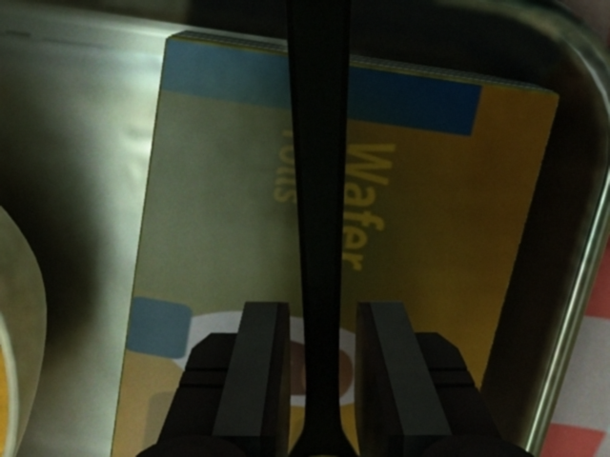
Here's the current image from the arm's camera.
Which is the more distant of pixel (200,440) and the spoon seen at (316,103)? the spoon seen at (316,103)
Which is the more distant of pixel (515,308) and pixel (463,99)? pixel (515,308)
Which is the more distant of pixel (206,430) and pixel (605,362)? pixel (605,362)
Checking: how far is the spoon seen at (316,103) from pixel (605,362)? 6.0 inches
